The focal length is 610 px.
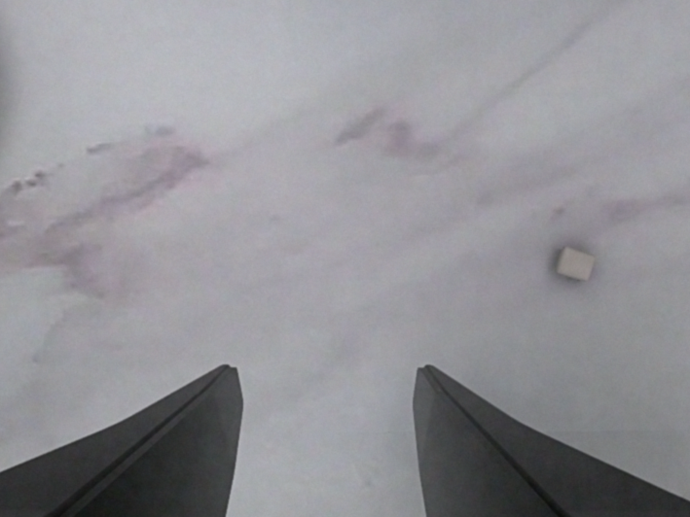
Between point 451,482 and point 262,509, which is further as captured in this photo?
point 262,509

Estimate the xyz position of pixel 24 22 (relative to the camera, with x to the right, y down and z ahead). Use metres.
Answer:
(-0.134, -0.098, 0.255)

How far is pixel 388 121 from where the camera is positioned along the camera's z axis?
256mm

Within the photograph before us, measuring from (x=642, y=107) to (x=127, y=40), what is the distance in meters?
0.216

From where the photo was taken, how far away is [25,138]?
26.0 cm

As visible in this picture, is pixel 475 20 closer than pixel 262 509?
Yes

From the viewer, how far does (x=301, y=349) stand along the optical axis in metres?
0.266

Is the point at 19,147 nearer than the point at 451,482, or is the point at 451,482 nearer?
the point at 451,482

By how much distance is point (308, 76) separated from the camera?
25.5cm

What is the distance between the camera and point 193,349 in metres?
0.267

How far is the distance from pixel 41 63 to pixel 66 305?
103 millimetres

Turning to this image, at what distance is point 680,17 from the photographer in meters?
0.250

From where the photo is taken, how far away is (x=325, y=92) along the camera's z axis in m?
0.255

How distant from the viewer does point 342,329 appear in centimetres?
26.5

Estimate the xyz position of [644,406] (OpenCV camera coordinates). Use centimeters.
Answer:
(13.1, 6.5, 26.6)

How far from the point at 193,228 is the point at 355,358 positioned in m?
0.090

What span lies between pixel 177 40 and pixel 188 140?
41 mm

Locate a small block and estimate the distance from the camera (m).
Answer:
(580, 261), 0.254 m
